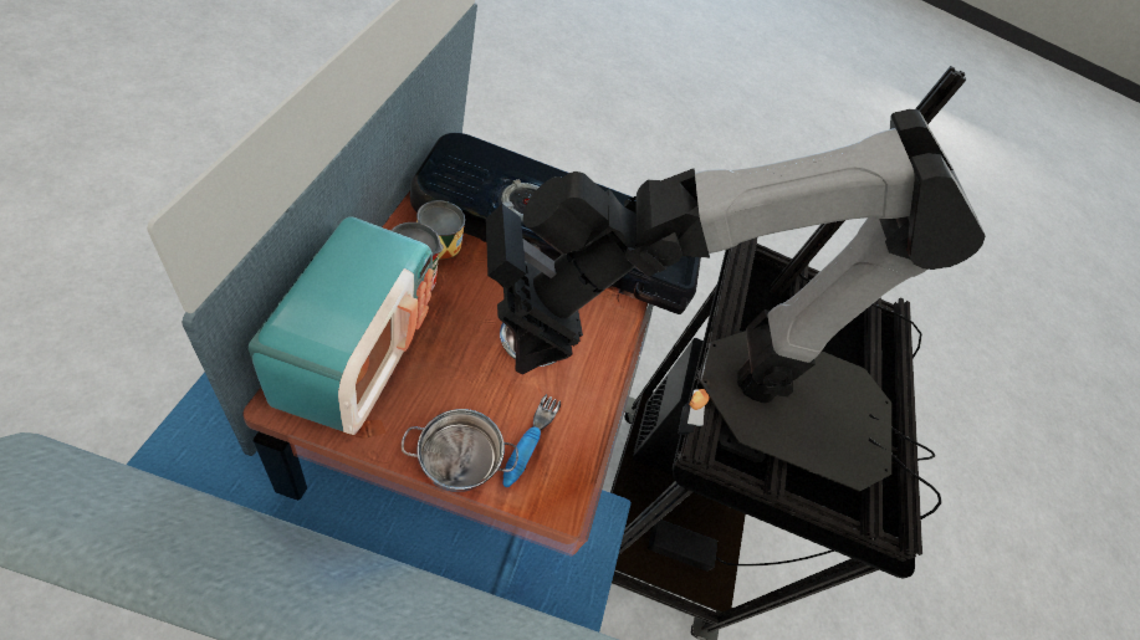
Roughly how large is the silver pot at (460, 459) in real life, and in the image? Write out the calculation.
Physical span ~ 9.9 cm
Edges: (421, 468), (499, 430)
Span in the image = sqrt((499 - 421)**2 + (468 - 430)**2) = 87 px
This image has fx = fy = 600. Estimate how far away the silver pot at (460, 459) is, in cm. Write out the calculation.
Distance = focal length * physical span / span in the image = 600 * 9.9 / 87 = 68.3 cm
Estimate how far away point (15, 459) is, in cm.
52.4
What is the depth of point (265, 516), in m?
0.58
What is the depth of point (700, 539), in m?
1.27
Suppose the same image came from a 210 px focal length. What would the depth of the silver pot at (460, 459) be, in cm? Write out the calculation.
Distance = focal length * physical span / span in the image = 210 * 9.9 / 87 = 23.9 cm
